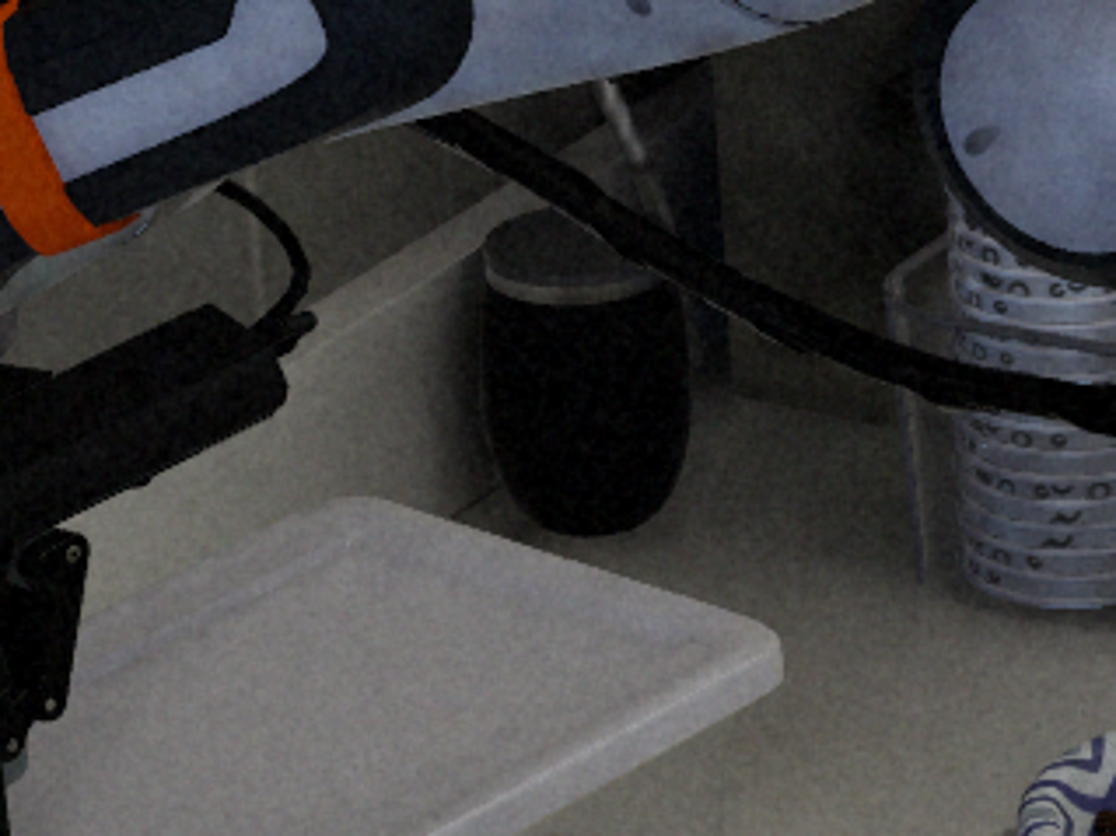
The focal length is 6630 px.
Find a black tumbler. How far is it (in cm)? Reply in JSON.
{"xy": [551, 397], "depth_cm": 251.6}
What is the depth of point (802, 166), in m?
2.60
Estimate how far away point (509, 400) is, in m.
2.53
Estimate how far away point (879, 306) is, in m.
2.60
